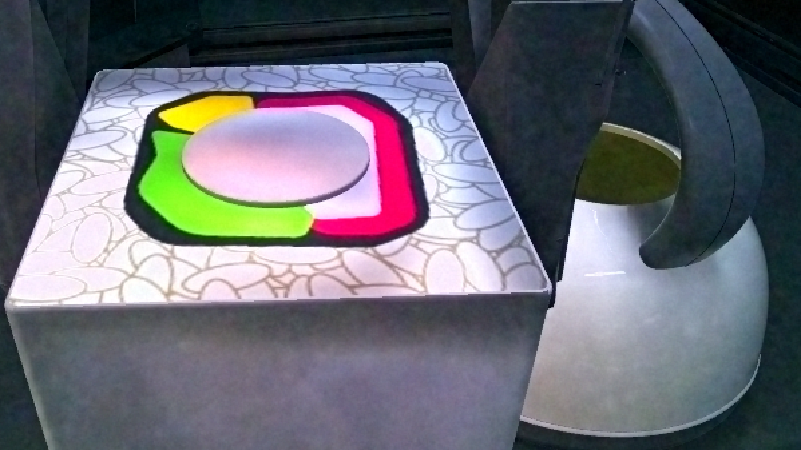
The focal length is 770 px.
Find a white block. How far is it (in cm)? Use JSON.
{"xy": [352, 202], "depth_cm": 6.0}
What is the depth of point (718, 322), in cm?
21.6
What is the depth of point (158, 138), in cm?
6.8
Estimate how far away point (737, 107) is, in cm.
19.2
